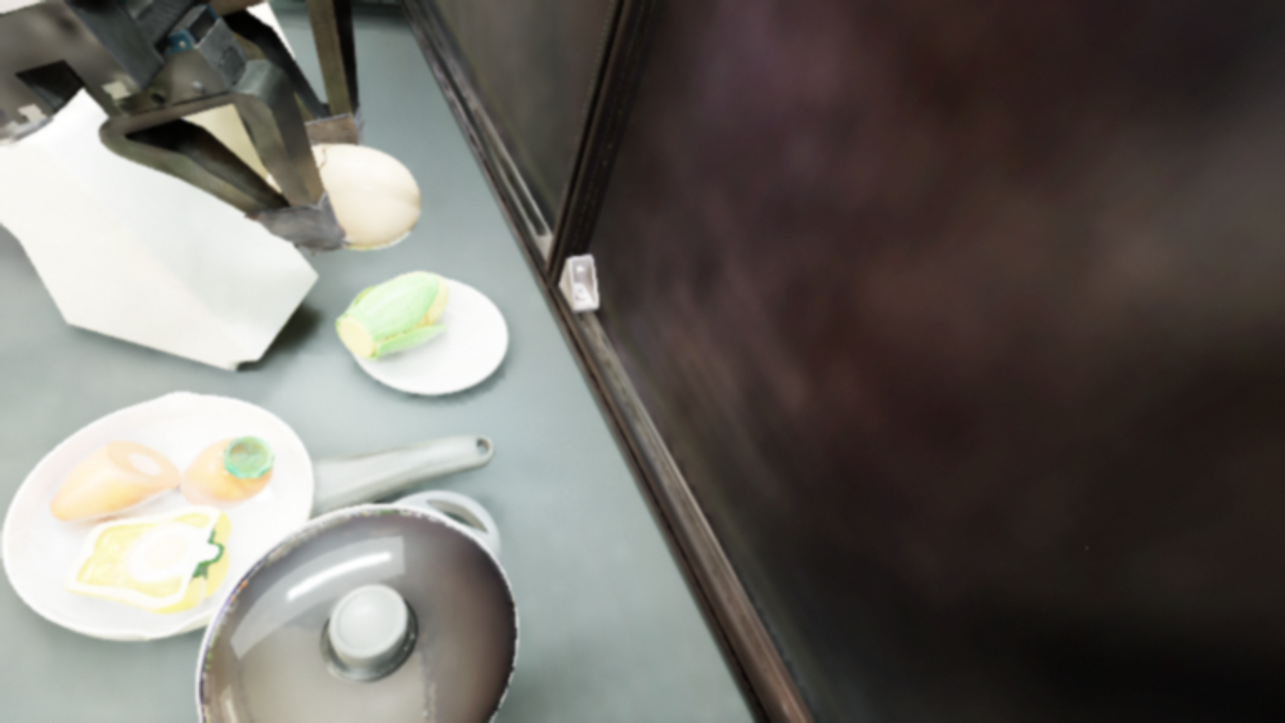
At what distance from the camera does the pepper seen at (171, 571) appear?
About 27.8 cm

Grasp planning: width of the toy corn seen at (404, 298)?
About 3.2 cm

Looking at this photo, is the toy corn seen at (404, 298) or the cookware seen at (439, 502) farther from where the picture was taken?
The toy corn

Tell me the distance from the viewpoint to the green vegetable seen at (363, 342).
About 37.6 cm

